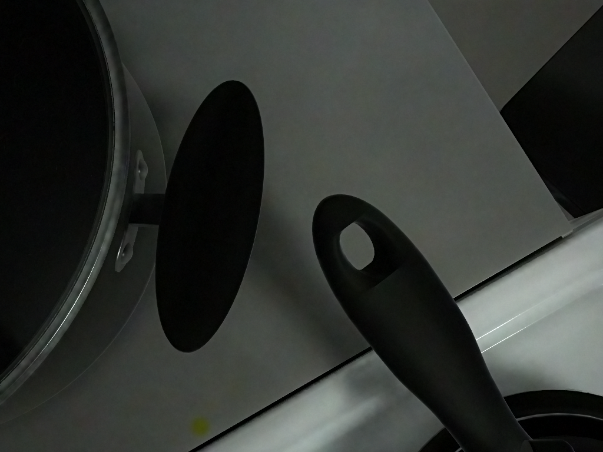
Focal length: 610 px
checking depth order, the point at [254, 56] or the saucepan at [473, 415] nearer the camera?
saucepan at [473, 415]
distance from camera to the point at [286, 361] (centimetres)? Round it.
30
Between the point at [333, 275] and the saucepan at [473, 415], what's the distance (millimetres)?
71
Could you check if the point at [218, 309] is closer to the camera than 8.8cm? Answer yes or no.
no
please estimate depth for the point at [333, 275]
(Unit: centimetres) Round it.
20
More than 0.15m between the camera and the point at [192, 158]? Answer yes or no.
yes
